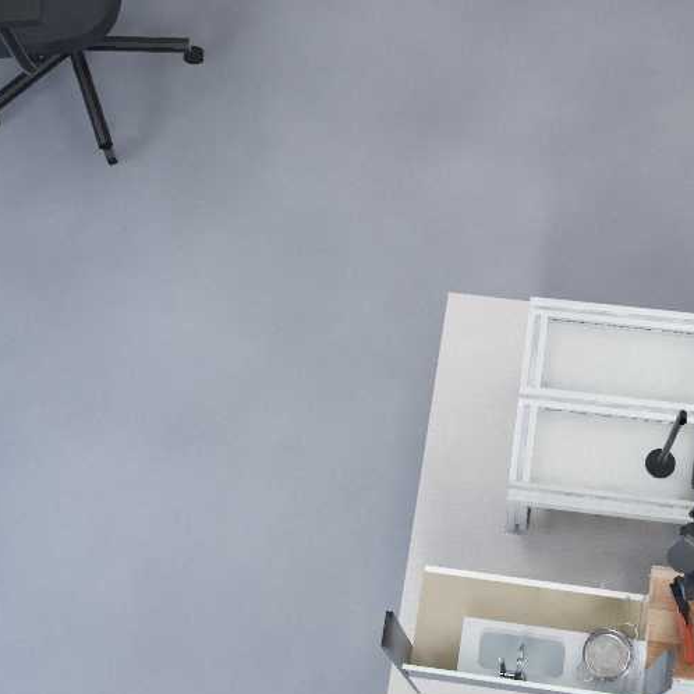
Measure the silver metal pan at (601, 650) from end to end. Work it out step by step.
Real size ≈ 10.1 cm
Opposite edges: (606, 627), (606, 681)
Size in pixels = 681 - 627 = 54 px
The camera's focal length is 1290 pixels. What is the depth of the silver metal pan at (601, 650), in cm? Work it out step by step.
Depth = focal length × real size / size in pixels = 1290 × 10.1 / 54 = 241.3 cm
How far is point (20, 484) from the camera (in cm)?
316.5
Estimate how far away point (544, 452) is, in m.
2.623
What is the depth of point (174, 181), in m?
3.386
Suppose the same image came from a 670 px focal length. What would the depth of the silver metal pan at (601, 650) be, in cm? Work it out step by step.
Depth = focal length × real size / size in pixels = 670 × 10.1 / 54 = 125.3 cm
